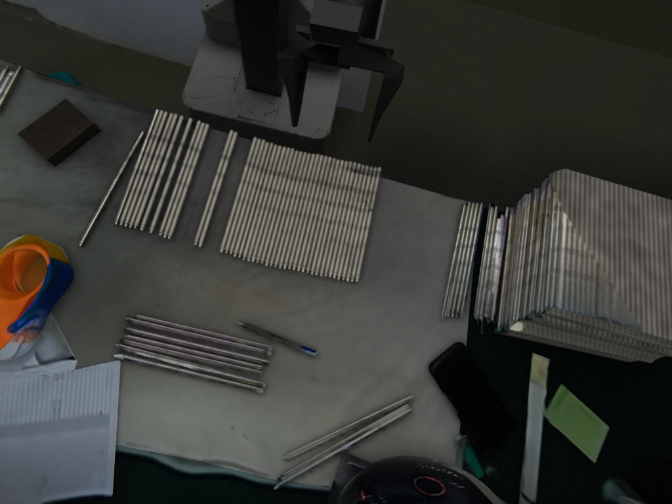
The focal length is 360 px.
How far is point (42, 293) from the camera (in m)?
0.534
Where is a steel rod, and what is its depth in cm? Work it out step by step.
Location: (102, 205)
Opposite edges: (79, 246), (143, 131)
Span in the image = sqrt((143 - 79)^2 + (246 - 131)^2) = 132 px
Real span ≈ 22.7 cm
Distance from the camera = focal length * real span / span in the image = 360 * 22.7 / 132 = 61.9 cm
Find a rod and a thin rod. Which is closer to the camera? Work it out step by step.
Rod: at (196, 373), depth ≈ 56.9 cm
Thin rod: at (346, 240), depth ≈ 65.2 cm
Compare the depths: 56.9 < 65.2
Closer: rod
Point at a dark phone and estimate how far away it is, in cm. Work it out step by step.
Location: (458, 361)
Opposite edges: (442, 352), (503, 443)
Span in the image = sqrt((503 - 442)^2 + (443 - 352)^2) = 110 px
Real span ≈ 17.3 cm
Distance from the camera = focal length * real span / span in the image = 360 * 17.3 / 110 = 56.6 cm
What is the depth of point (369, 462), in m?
0.572
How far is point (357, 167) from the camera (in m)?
0.690
